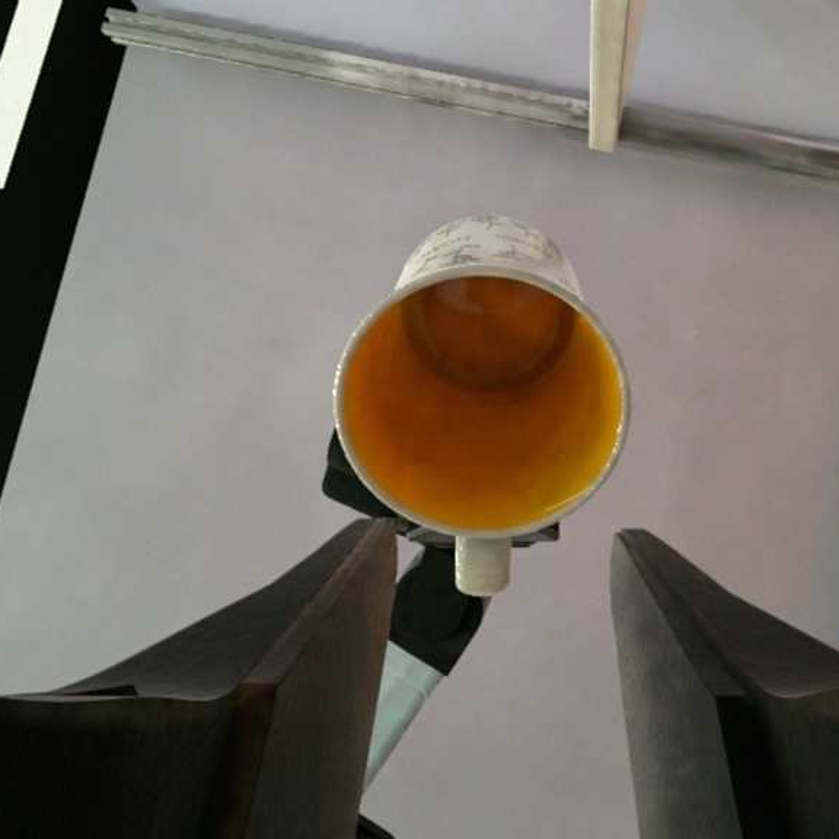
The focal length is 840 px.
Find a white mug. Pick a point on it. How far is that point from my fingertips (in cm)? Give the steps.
Where the fingertips would meet: at (498, 504), depth: about 14.0 cm
White mug: at (530, 388), depth: about 35.5 cm
Ahead = object depth - fingertip depth = 35.5 - 14.0 = 21.5 cm
Right of the fingertips: about 0.6 cm
Down from the fingertips: about -2.7 cm
Straight-line distance = sqrt(ahead^2 + right^2 + down^2) = sqrt(21.5^2 + 0.6^2 + (-2.7)^2) = 21.7 cm
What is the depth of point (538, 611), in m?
0.919
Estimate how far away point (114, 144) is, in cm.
99.6
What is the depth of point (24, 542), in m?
0.943
